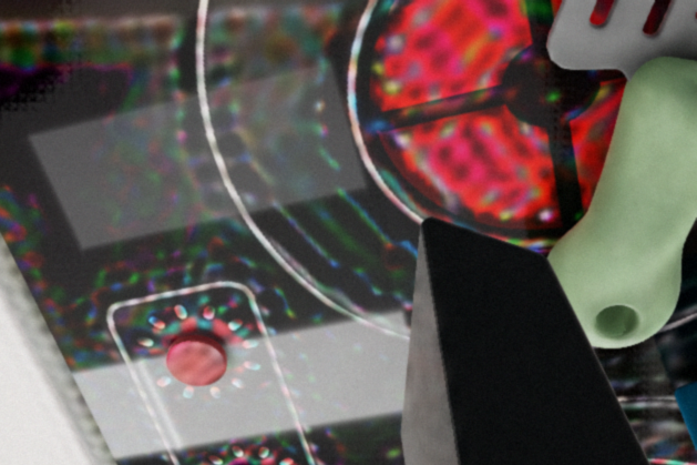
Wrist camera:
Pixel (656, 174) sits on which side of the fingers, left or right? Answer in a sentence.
Pretty sure it's right.
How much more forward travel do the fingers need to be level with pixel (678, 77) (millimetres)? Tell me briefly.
About 60 millimeters, forward only.
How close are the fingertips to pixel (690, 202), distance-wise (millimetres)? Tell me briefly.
About 93 millimeters straight-line.
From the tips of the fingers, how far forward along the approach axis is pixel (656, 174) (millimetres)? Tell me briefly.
Pixel (656, 174): 57 millimeters.
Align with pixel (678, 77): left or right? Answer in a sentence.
I'd say right.
